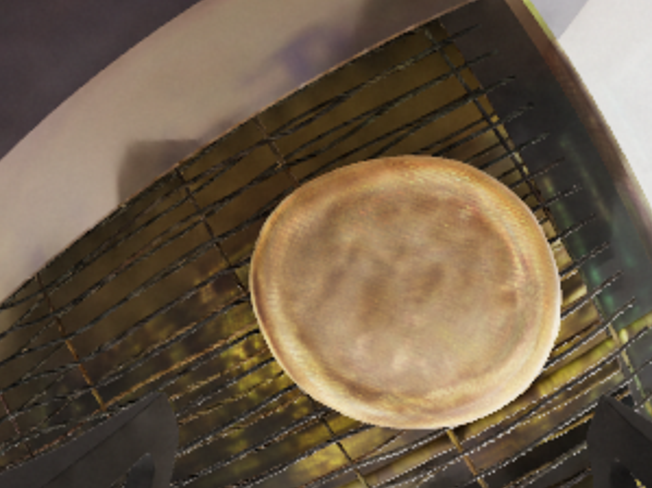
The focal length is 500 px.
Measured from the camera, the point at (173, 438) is 111 millimetres away.
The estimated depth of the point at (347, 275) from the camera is 174 millimetres.
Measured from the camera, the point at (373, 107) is 222 millimetres away.
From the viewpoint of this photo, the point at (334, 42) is 118 millimetres away.
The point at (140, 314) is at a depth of 241 millimetres.
